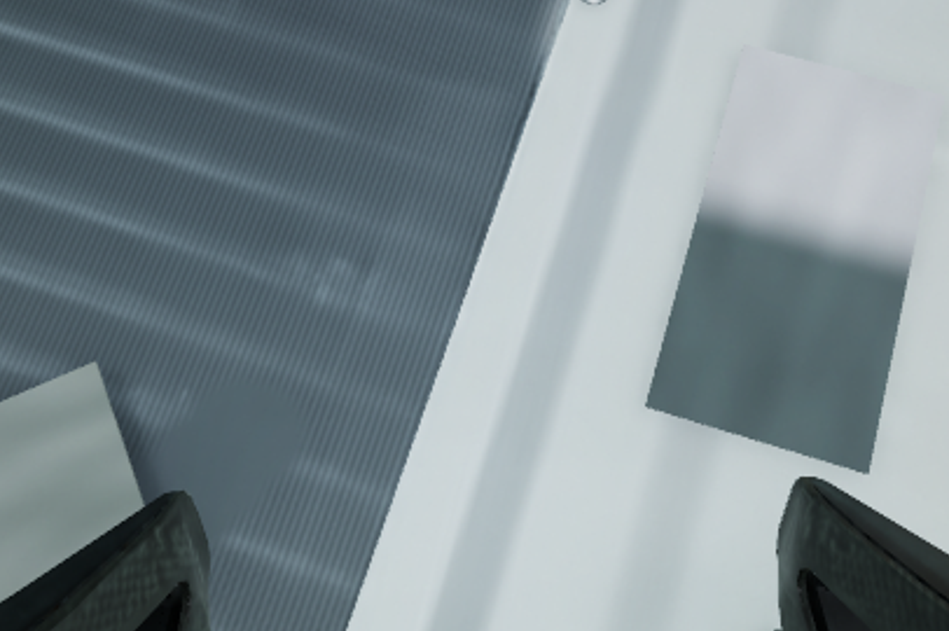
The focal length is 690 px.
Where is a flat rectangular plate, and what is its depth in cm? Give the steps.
Position in the image: (786, 302)
Edges: (691, 229), (906, 285)
Apparent span = √((906 - 691)² + (285 - 229)²) = 222 px
Actual span ≈ 5.4 cm
Depth = focal length · actual span / apparent span = 690 · 5.4 / 222 = 16.8 cm
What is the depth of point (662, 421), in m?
0.167
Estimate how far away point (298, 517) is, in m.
0.166
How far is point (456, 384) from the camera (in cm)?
17.0
